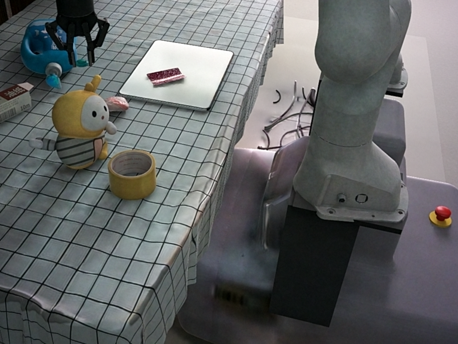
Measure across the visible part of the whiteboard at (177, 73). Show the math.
Real size: about 22.8 cm
Edges: (135, 66), (222, 81)
Size in the image = sqrt((222 - 135)^2 + (81 - 66)^2) = 88 px
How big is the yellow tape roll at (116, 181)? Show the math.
Real size: about 8.7 cm
Edges: (108, 176), (156, 173)
Size in the image = sqrt((156 - 108)^2 + (176 - 173)^2) = 48 px
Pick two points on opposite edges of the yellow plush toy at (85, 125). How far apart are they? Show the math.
Real size: about 11.5 cm
Edges: (54, 103), (104, 138)
Size in the image = sqrt((104 - 54)^2 + (138 - 103)^2) = 61 px
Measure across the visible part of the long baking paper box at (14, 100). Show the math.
Real size: about 5.9 cm
Edges: (8, 88), (20, 112)
Size in the image = sqrt((20 - 8)^2 + (112 - 88)^2) = 27 px
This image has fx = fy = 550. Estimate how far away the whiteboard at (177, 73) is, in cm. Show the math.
Distance = focal length * real size / size in the image = 550 * 22.8 / 88 = 142.5 cm
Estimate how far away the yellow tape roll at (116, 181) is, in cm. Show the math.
Distance = focal length * real size / size in the image = 550 * 8.7 / 48 = 99.7 cm
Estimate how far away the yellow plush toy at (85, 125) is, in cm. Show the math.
Distance = focal length * real size / size in the image = 550 * 11.5 / 61 = 103.7 cm
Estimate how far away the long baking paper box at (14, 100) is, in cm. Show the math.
Distance = focal length * real size / size in the image = 550 * 5.9 / 27 = 120.2 cm
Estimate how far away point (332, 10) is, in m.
0.800
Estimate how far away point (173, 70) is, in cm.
139.6
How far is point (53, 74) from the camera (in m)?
1.281
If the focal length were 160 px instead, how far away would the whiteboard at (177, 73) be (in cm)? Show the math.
Distance = focal length * real size / size in the image = 160 * 22.8 / 88 = 41.5 cm
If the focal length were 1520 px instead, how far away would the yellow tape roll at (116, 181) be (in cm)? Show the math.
Distance = focal length * real size / size in the image = 1520 * 8.7 / 48 = 275.5 cm
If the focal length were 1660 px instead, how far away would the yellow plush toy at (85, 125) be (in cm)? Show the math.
Distance = focal length * real size / size in the image = 1660 * 11.5 / 61 = 313.0 cm
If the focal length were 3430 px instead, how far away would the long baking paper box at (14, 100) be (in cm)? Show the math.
Distance = focal length * real size / size in the image = 3430 * 5.9 / 27 = 749.5 cm
